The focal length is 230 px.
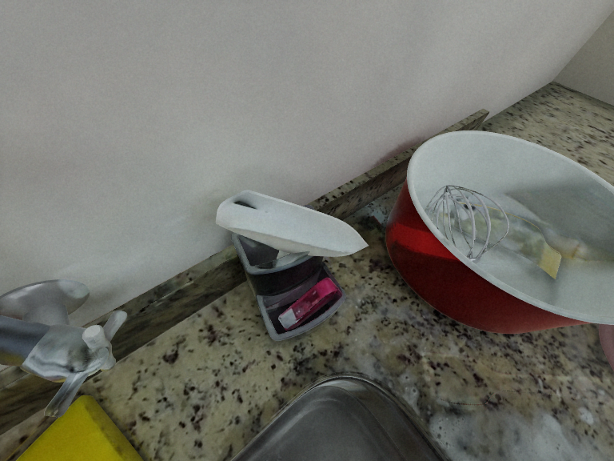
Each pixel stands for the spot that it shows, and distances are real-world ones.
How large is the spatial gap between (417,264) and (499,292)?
9.2 centimetres

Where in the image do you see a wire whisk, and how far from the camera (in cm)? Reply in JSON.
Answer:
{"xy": [476, 260], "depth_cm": 35.2}

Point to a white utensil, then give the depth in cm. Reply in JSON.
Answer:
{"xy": [234, 215], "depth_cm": 17.2}

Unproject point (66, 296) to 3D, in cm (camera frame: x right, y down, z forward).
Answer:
(-19.2, 5.3, 18.6)

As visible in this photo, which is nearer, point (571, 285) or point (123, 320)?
point (123, 320)

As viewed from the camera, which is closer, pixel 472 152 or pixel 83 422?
pixel 83 422

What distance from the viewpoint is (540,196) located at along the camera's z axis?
15.88 inches

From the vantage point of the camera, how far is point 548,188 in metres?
0.392

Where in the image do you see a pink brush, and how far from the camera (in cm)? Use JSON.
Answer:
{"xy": [306, 303], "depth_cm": 27.3}

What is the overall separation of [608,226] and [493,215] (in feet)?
0.432

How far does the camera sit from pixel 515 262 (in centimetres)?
40.5

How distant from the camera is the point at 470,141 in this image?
1.302 feet

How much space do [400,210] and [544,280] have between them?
28.7 cm

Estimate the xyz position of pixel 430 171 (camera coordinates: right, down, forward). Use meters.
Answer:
(0.228, -0.108, 0.430)

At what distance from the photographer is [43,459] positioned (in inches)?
8.39

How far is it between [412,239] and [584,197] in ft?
0.969

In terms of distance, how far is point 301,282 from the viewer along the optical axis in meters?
0.290

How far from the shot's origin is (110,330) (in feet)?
0.524

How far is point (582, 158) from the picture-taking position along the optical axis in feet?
1.888

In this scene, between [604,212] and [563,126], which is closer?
[604,212]
